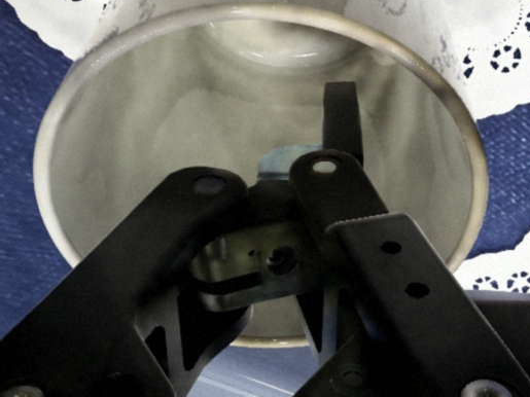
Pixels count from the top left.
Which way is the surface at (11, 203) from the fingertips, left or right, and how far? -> 16.1 centimeters to the left
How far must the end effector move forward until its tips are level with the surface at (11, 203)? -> ~11.7 centimeters
